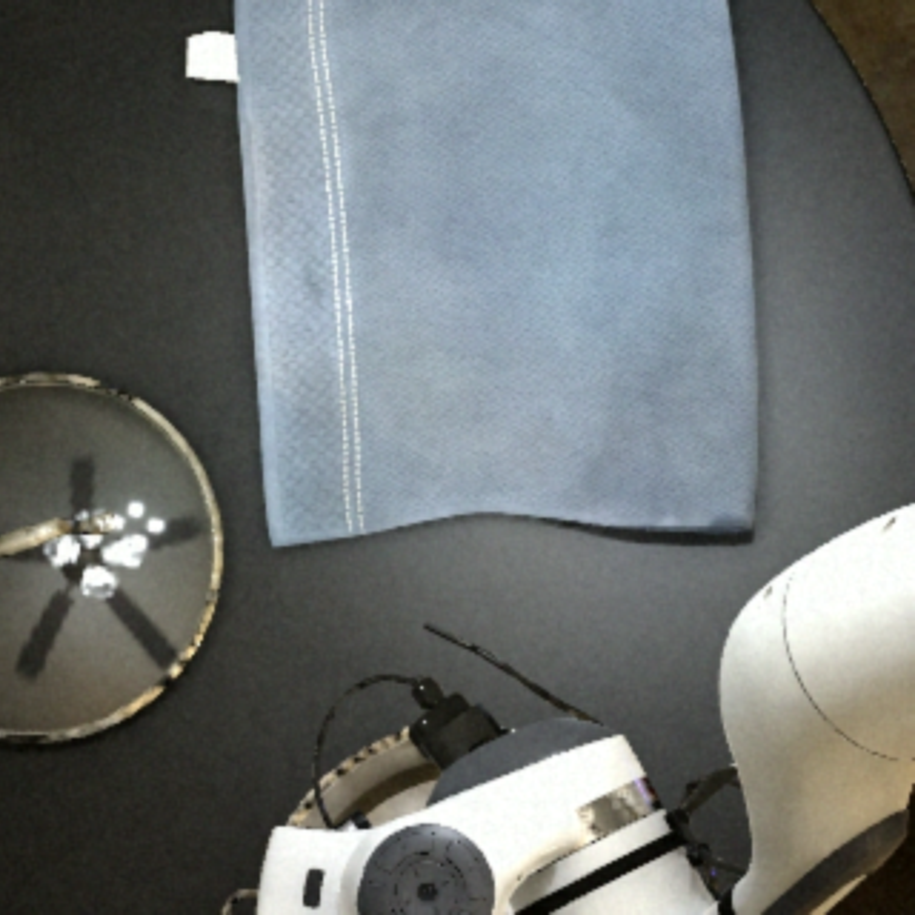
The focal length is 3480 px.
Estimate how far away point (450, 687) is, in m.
2.295
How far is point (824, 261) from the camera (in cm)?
231.8
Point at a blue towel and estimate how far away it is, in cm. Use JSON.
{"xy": [416, 207], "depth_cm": 236.3}
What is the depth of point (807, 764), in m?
1.634
